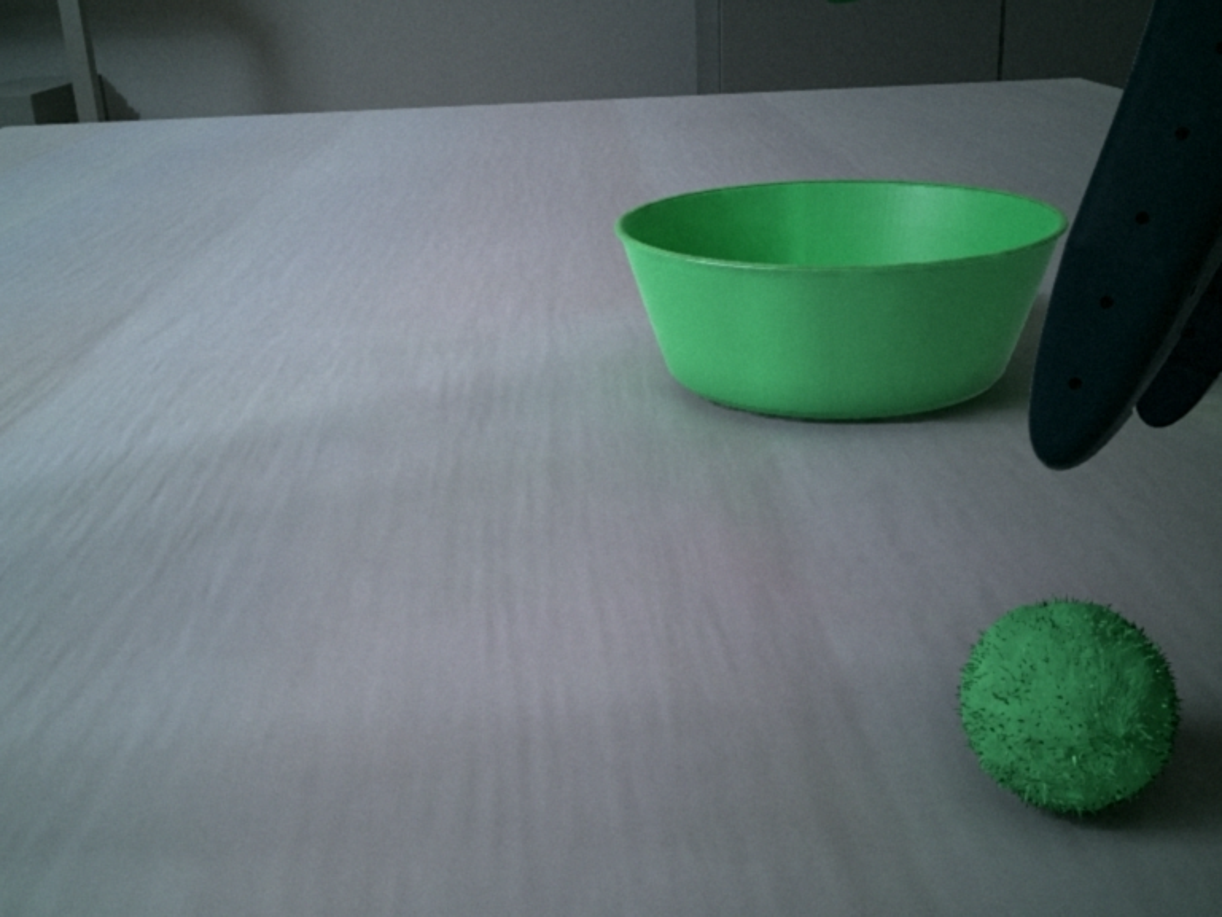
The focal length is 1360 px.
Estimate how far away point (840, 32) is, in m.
1.92
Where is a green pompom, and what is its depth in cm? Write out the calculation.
Pixel: (1042, 683)
Edges: (1027, 605), (1108, 806)
Span in pixels = √((1108 − 1027)² + (806 − 605)²) = 217 px
Real span ≈ 2.7 cm
Depth = focal length × real span / span in pixels = 1360 × 2.7 / 217 = 16.9 cm
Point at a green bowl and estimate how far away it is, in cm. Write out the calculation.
Pixel: (826, 327)
Edges: (642, 299), (1033, 299)
Span in pixels = 1033 − 642 = 391 px
Real span ≈ 9.4 cm
Depth = focal length × real span / span in pixels = 1360 × 9.4 / 391 = 32.7 cm
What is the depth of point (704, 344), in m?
0.33
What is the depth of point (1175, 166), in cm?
14.9
